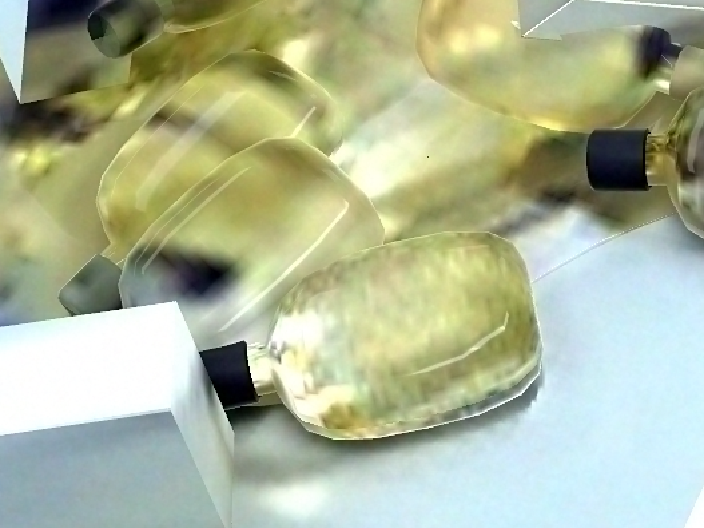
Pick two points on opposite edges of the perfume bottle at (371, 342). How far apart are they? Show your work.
Physical span ≈ 4.4 cm
Opposite edges: (349, 254), (394, 434)
Span in pixels = √((394 - 349)² + (434 - 254)²) = 186 px
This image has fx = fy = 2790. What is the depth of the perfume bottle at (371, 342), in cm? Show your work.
Distance = focal length · physical span / span in pixels = 2790 · 4.4 / 186 = 66.0 cm
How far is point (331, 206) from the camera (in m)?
0.648
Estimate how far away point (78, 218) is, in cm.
68.9
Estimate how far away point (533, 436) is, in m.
0.625
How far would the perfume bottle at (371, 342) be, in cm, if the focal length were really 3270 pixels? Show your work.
Distance = focal length · physical span / span in pixels = 3270 · 4.4 / 186 = 77.4 cm
